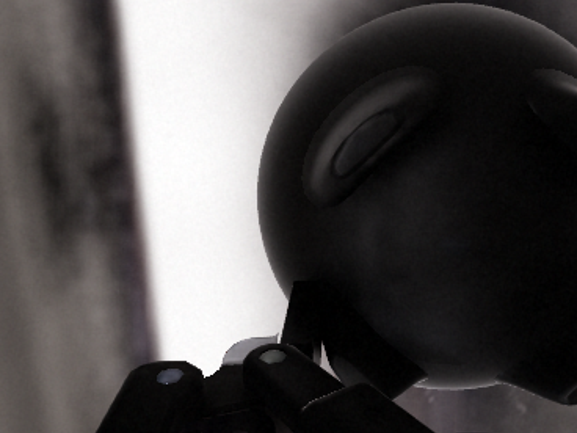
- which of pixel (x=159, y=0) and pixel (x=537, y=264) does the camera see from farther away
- pixel (x=159, y=0)
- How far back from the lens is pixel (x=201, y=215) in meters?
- 0.207 metres
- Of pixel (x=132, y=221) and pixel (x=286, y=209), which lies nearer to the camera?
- pixel (x=286, y=209)
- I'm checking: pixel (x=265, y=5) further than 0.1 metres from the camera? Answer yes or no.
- yes
